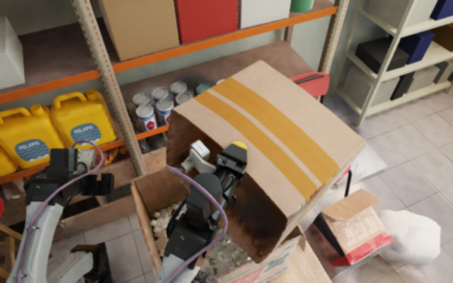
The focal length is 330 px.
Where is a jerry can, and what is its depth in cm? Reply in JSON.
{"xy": [69, 113], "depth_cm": 149.7}
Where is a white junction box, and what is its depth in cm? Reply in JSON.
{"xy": [163, 221], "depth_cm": 135.4}
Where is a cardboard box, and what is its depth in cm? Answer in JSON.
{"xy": [337, 242], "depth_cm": 170.4}
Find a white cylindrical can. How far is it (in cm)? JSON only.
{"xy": [140, 97], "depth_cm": 177.2}
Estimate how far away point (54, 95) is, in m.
1.95
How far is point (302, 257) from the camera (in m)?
1.34
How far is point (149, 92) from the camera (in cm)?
197.4
